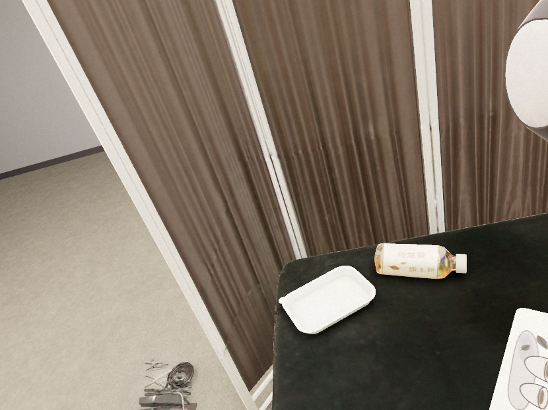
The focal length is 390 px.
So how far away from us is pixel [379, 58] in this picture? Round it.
1.2 m
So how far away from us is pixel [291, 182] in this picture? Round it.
1.4 m
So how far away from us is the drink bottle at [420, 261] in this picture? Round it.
0.8 m
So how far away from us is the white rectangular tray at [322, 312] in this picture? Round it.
0.9 m
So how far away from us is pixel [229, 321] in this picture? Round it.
1.3 m
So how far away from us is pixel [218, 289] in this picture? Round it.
1.2 m
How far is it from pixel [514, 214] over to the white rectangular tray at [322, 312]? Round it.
1.1 m
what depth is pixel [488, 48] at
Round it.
1.2 m
